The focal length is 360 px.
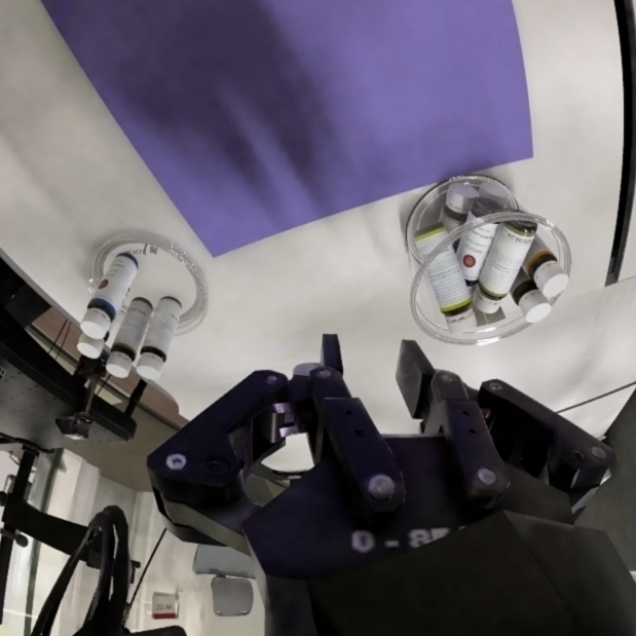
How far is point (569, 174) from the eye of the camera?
21.4 cm

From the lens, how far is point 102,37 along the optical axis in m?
0.143

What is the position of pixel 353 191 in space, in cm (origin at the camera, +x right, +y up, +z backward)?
(2.5, 8.8, -23.8)

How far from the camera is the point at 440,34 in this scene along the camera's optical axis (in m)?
0.153

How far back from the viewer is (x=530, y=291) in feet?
0.712

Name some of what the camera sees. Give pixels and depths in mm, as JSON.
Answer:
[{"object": "white bottle", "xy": [131, 339], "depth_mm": 282}]

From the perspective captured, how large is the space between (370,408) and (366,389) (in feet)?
0.176

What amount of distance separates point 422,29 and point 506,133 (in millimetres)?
91

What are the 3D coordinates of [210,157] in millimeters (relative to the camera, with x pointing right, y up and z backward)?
(-73, 107, -216)

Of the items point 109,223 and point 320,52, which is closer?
point 320,52

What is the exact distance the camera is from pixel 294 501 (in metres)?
0.073

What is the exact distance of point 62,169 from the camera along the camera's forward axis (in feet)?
0.692

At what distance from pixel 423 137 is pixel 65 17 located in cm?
25.1

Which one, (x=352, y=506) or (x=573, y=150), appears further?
(x=573, y=150)

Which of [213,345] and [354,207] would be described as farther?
[213,345]

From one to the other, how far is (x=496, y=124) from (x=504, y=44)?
0.186 ft

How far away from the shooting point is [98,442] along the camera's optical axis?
1.552 ft

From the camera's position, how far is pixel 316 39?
0.160 meters
